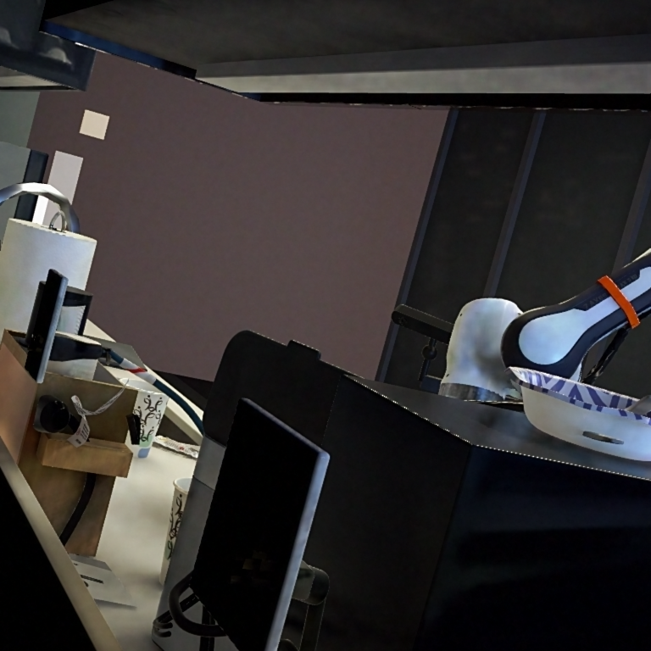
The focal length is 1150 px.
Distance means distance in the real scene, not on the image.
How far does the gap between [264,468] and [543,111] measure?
0.56 metres

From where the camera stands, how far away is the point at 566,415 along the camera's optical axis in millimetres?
809

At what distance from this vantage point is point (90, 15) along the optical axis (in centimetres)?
136.4

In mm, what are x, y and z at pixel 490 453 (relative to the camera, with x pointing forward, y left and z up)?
(698, -100, -78)

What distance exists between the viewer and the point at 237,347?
1113mm

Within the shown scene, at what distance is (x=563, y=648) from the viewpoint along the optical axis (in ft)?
2.45

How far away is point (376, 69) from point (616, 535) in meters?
0.51

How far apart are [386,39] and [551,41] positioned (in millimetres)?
210

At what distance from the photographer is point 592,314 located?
4.713 feet

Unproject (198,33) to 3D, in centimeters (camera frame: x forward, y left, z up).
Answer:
(126.8, 13.9, 32.1)

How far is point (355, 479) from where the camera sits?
81.6 cm

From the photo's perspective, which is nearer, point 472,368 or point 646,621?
point 646,621

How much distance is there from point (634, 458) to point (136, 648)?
53.6 cm

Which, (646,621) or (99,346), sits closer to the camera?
(646,621)

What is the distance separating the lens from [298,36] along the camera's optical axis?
1.10m

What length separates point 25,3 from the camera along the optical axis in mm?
2711

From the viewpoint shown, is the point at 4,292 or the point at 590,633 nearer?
the point at 590,633
